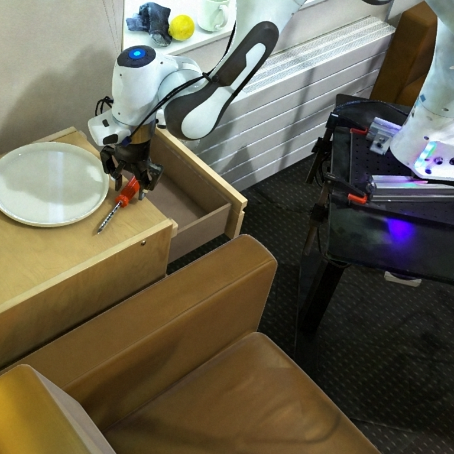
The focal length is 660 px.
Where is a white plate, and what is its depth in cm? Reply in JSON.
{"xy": [58, 191], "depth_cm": 145.2}
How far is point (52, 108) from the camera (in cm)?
168.0
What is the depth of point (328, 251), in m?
1.40
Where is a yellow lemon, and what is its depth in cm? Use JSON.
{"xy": [180, 29], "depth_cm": 180.5}
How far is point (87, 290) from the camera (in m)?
1.37
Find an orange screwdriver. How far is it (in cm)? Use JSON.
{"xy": [124, 197], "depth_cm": 142.6}
